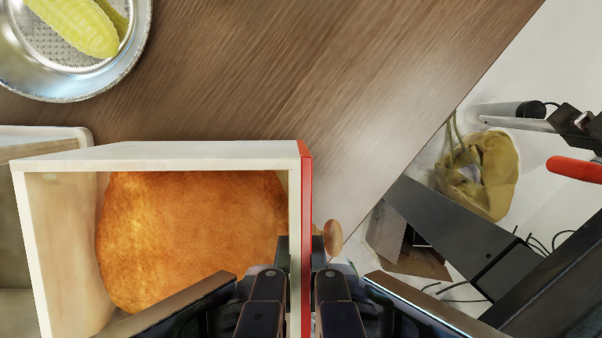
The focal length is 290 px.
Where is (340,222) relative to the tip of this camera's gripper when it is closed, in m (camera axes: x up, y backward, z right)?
(0.002, -0.080, 0.033)

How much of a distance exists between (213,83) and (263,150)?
0.097 m

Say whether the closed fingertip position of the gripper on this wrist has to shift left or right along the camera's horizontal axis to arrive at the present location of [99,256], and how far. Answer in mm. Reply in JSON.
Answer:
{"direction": "left", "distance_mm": 114}

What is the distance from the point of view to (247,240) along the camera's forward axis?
0.532 ft

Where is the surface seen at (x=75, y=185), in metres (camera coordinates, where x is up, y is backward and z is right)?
(-0.008, -0.155, -0.119)

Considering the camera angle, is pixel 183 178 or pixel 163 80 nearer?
pixel 183 178

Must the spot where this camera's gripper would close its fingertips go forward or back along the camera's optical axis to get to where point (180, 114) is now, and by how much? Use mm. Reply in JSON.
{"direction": "forward", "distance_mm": 63}

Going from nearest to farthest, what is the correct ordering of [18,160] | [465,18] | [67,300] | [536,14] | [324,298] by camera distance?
[324,298] → [18,160] → [67,300] → [465,18] → [536,14]

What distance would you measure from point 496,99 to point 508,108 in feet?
0.721

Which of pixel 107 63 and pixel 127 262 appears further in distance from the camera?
pixel 107 63

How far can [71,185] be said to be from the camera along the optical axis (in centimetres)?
15.2

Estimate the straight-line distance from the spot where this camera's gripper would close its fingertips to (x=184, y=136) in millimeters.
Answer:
133

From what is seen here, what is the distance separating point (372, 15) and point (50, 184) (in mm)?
220

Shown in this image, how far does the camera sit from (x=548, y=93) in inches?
35.73

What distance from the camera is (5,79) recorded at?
0.650ft

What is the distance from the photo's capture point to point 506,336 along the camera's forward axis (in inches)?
3.16

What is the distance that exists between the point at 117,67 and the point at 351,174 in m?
0.188

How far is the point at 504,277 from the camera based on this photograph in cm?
33.1

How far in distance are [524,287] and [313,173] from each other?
0.586 feet

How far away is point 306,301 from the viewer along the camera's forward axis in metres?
0.140

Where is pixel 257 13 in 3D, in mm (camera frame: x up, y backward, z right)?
(112, -212, -31)

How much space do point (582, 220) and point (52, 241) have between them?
4.464ft

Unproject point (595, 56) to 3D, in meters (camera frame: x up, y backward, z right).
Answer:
(0.341, -0.889, 0.893)

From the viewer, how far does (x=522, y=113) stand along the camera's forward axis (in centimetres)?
67.5

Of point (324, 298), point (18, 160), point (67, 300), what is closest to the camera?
point (324, 298)

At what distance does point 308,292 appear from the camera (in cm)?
14.0

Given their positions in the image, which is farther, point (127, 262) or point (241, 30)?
point (241, 30)
